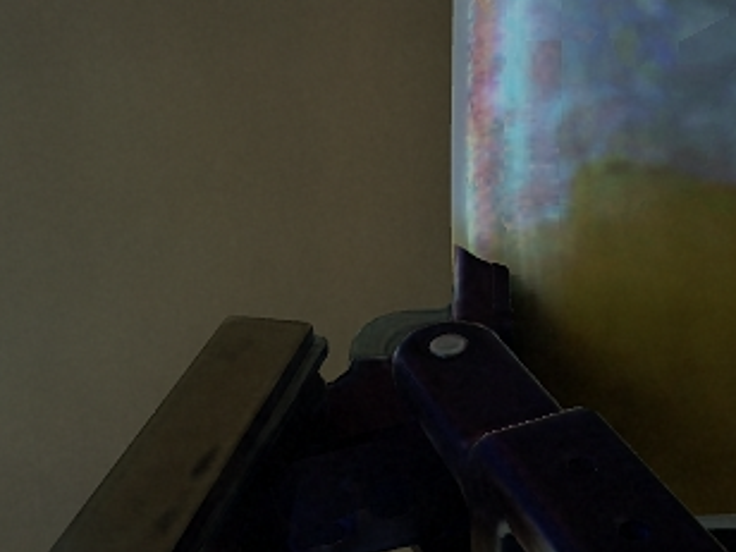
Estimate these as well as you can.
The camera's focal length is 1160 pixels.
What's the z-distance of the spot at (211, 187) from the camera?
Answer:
207 millimeters
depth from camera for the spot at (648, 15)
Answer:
137 millimeters
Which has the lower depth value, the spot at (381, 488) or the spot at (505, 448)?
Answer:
the spot at (505, 448)
